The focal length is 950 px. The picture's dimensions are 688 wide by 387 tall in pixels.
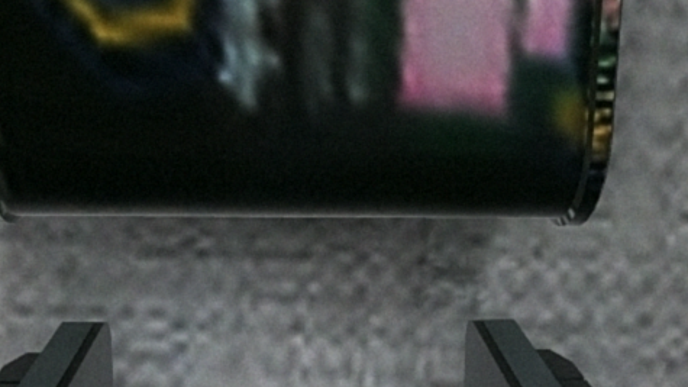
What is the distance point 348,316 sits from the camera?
188mm

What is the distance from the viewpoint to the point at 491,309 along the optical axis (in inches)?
7.44

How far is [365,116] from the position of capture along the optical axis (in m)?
0.127

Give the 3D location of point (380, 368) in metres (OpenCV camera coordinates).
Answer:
(0.007, 0.035, 0.191)

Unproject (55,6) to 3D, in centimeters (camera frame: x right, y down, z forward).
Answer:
(-3.8, -2.4, 12.1)

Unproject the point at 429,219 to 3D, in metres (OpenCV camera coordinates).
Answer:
(0.016, 0.005, 0.184)

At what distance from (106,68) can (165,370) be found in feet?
0.274

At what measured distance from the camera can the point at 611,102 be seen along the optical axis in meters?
0.127

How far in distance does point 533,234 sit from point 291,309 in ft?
0.162

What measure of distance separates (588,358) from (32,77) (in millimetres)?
123

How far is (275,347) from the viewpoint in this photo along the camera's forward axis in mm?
189

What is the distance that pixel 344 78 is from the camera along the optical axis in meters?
0.125

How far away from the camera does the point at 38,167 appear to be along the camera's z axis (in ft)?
0.418

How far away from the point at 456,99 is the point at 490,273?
0.223 feet

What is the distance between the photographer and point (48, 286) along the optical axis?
0.184 metres

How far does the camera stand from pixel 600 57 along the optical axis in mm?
125
